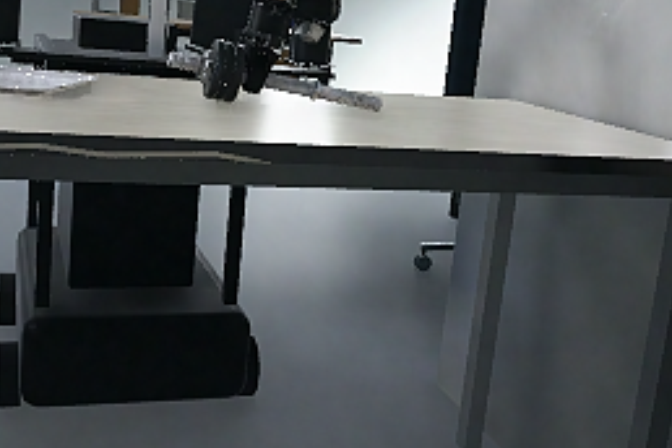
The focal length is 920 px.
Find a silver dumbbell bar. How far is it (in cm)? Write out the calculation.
Pixel: (277, 84)
Endpoints: (266, 82), (382, 103)
Size in the image = √((382 − 266)² + (103 − 82)²) = 118 px
Real size ≈ 19.7 cm
Distance from the camera = focal length × real size / size in the image = 920 × 19.7 / 118 = 153.6 cm
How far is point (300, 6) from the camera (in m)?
1.809
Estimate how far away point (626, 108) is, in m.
1.624
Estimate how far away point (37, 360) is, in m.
1.829
